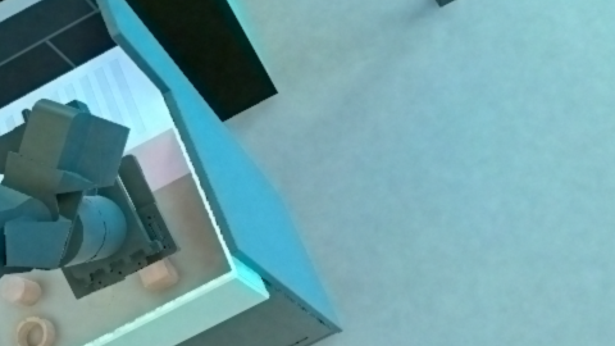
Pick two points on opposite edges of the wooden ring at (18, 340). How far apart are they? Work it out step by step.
True size ≈ 4.3 cm
Edge pixels: (14, 335), (55, 335)
Size in the image = 55 - 14 = 41 px
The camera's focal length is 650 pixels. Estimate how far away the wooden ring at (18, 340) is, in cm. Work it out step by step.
Depth = focal length · true size / size in the image = 650 · 4.3 / 41 = 68.2 cm
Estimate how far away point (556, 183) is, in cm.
108.9
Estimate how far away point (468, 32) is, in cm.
118.7
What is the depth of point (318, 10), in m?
1.260
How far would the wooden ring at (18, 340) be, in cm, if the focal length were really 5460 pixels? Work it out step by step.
Depth = focal length · true size / size in the image = 5460 · 4.3 / 41 = 572.6 cm
